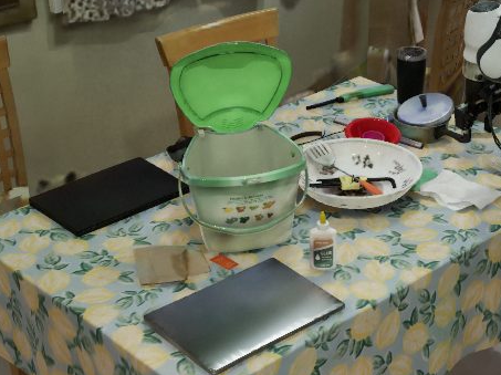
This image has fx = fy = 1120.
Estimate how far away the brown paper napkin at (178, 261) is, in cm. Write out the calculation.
Actual size ≈ 15.6 cm
Opposite edges: (136, 267), (205, 258)
Size in pixels = √((205 − 136)² + (267 − 258)²) = 70 px
Depth = focal length × actual size ÷ size in pixels = 1120 × 15.6 ÷ 70 = 249.6 cm
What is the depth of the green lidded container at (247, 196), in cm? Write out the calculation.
Actual size ≈ 46.9 cm
Opposite edges: (222, 43), (253, 248)
Size in pixels = √((253 − 222)² + (248 − 43)²) = 207 px
Depth = focal length × actual size ÷ size in pixels = 1120 × 46.9 ÷ 207 = 253.8 cm
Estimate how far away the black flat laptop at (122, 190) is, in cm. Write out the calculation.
Actual size ≈ 33.4 cm
Opposite edges: (50, 219), (169, 173)
Size in pixels = √((169 − 50)² + (219 − 173)²) = 128 px
Depth = focal length × actual size ÷ size in pixels = 1120 × 33.4 ÷ 128 = 292.2 cm
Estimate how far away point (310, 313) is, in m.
2.319
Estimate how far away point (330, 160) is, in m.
2.860
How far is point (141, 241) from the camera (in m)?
2.608
